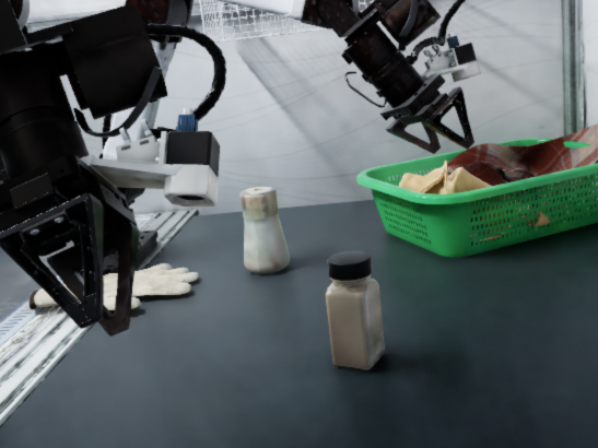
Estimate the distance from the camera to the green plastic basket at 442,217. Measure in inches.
37.5
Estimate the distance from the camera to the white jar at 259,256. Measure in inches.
39.2
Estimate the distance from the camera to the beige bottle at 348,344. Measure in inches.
27.2
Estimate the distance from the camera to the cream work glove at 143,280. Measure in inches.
39.5
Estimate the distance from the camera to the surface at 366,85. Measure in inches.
53.3
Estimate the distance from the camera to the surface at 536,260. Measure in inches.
36.6
